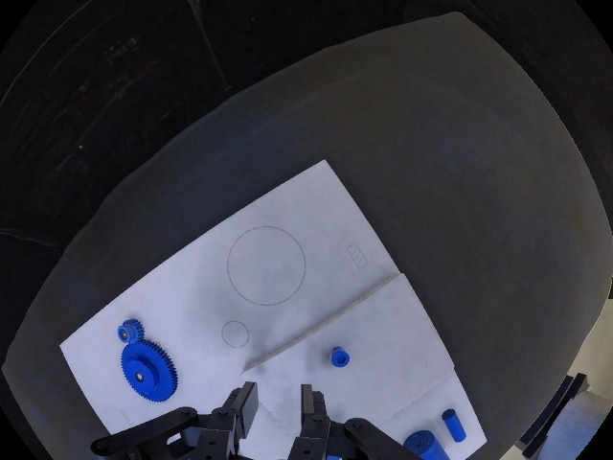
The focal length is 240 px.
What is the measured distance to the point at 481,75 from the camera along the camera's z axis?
0.24m

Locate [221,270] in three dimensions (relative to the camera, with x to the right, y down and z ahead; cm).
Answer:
(-6.8, 3.3, 18.6)

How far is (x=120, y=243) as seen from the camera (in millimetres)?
193

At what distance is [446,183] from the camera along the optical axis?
0.21 metres

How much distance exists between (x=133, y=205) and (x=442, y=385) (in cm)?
34.2

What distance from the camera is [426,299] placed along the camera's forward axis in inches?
7.54

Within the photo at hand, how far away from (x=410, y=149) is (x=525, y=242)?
0.587 ft

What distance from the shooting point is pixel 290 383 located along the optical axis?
0.16 metres

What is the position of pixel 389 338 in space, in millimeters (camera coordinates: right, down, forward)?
(63, 83, 167)

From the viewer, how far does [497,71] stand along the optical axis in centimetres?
24.2

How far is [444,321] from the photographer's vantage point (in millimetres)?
189

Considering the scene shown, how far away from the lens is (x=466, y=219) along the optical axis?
0.20 metres

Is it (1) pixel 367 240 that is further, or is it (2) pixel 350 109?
(2) pixel 350 109

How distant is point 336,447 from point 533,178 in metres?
0.35

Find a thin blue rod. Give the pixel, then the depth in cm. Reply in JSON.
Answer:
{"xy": [454, 425], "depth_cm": 15.1}

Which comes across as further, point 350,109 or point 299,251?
point 350,109

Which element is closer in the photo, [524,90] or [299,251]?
[299,251]

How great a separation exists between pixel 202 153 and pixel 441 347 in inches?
10.70
